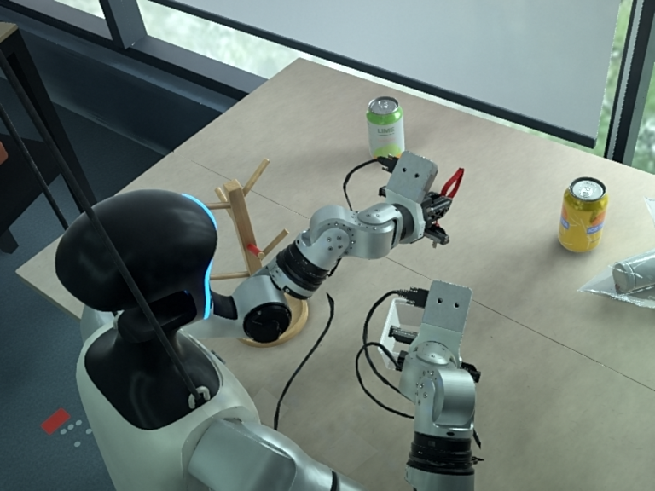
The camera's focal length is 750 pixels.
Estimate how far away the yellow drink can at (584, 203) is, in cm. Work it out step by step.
Real size ≈ 12.1 cm
Edge pixels: (575, 252), (590, 177)
Size in the image = √((590 - 575)² + (252 - 177)²) = 76 px
Depth = focal length · real size / size in the image = 750 · 12.1 / 76 = 119.4 cm
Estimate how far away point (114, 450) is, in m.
0.78
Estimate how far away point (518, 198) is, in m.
1.31
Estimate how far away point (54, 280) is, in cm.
130.0
